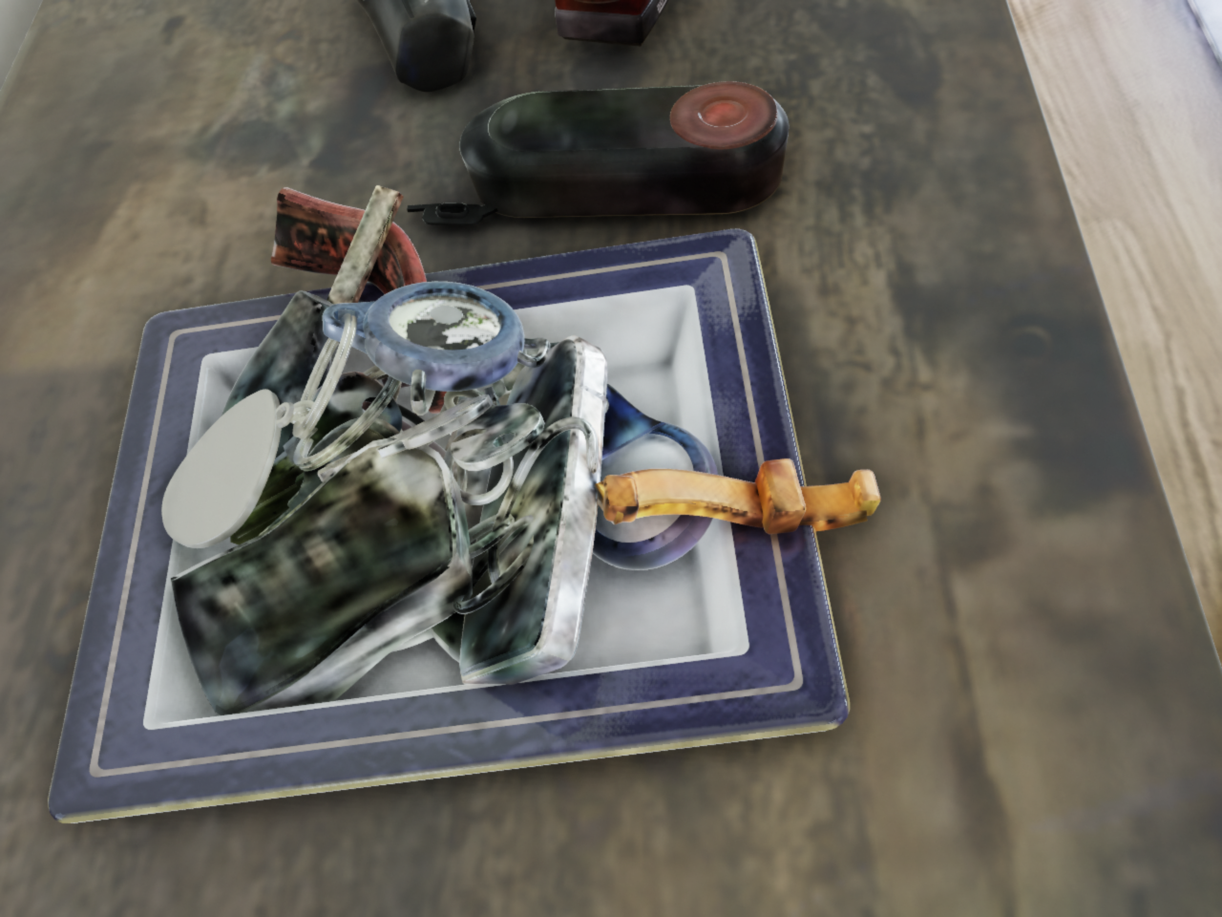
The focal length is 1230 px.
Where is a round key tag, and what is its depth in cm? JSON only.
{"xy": [411, 317], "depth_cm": 27.7}
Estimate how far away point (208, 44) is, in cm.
45.1
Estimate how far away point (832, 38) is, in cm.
40.9
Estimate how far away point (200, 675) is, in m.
0.27
